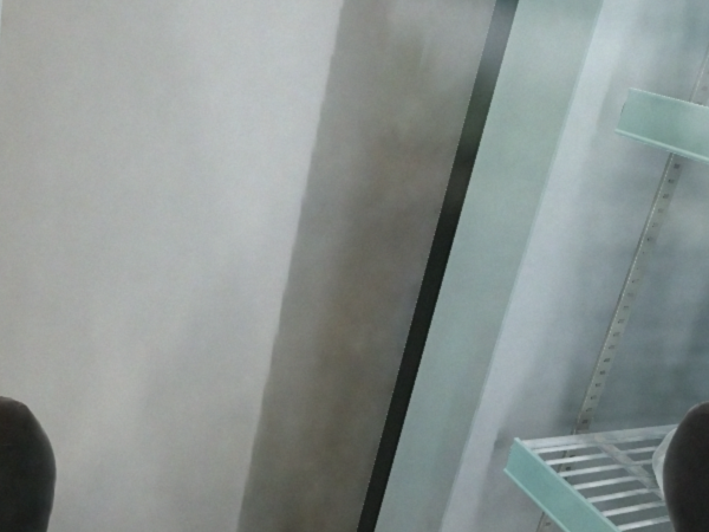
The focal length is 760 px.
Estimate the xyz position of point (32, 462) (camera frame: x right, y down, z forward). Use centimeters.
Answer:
(-4.9, 3.0, 11.6)

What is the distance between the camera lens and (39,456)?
119 millimetres

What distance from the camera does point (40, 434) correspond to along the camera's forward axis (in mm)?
123

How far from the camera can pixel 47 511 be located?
0.118m

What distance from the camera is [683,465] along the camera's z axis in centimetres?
11.6

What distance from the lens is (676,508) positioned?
11.5cm

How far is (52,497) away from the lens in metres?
0.121

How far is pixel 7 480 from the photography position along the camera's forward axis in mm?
109

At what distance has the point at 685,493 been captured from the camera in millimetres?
113

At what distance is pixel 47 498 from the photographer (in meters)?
0.119

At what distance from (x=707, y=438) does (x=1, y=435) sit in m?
0.106

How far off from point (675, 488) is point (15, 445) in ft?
0.331

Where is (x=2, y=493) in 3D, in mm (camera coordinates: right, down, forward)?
(-50, 32, 107)

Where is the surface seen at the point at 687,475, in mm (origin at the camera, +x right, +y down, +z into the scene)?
(50, 32, 114)
